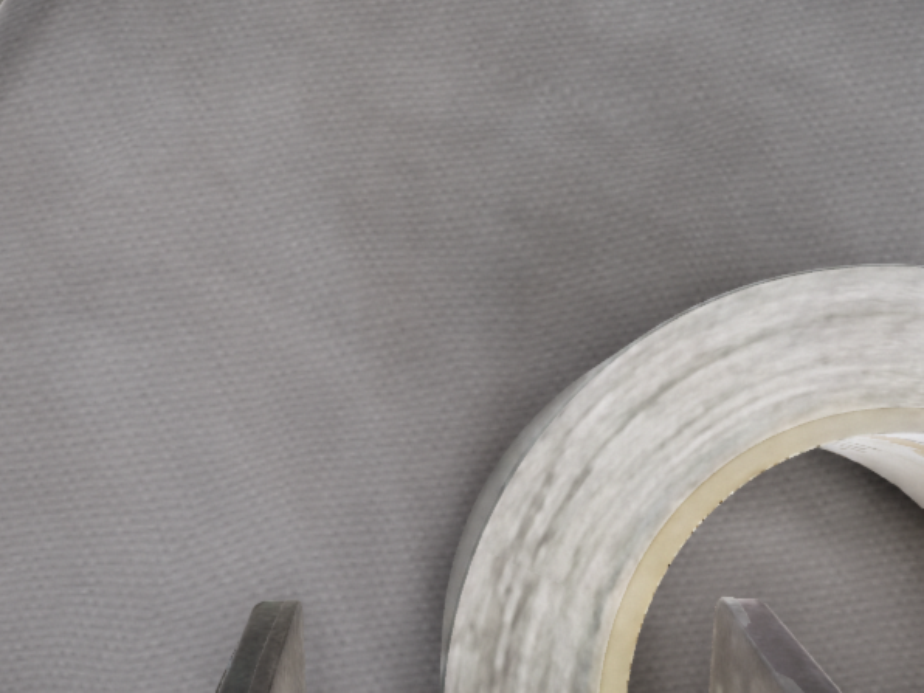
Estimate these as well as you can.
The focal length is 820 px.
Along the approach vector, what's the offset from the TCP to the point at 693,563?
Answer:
0.031 metres
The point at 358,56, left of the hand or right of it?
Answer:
Left
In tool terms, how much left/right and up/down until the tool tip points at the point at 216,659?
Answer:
Left: 0.050 metres, then down: 0.020 metres
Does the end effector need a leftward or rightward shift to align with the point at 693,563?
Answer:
Right
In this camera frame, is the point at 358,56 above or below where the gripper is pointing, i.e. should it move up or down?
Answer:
Up
